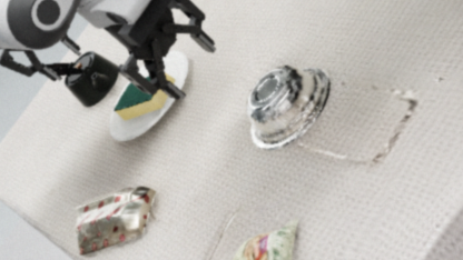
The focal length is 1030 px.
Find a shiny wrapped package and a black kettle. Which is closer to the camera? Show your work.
Shiny wrapped package: pixel (104, 220), depth ≈ 146.7 cm
Black kettle: pixel (100, 67), depth ≈ 180.4 cm
Comparison: 146.7 < 180.4
Closer: shiny wrapped package
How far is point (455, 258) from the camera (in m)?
1.04
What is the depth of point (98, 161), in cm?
168.4
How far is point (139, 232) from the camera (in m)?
1.44
